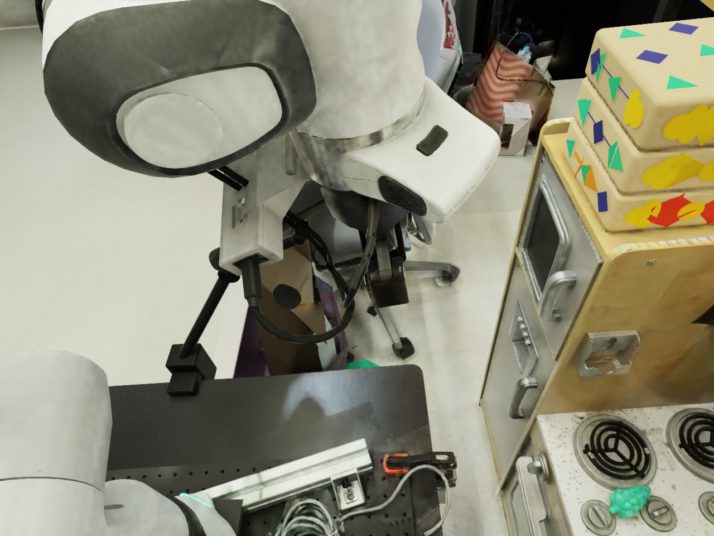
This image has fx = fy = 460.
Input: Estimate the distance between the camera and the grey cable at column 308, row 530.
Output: 0.638m
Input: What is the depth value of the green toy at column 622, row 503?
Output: 0.736m
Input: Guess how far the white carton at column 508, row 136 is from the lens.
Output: 2.220m
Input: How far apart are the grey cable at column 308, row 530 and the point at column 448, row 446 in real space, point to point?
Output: 0.867m
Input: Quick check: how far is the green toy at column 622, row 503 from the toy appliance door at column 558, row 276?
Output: 0.403m
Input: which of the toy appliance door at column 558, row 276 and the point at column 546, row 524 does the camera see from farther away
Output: the point at column 546, row 524
